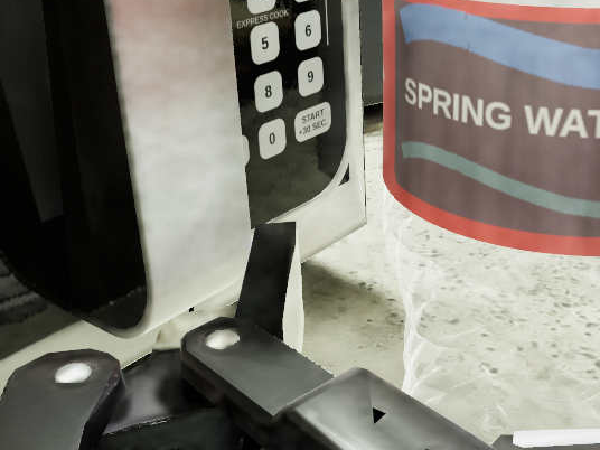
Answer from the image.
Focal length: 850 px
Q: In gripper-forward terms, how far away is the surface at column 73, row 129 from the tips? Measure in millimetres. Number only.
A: 21
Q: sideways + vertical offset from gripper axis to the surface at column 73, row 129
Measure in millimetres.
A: 93 to the left and 14 up
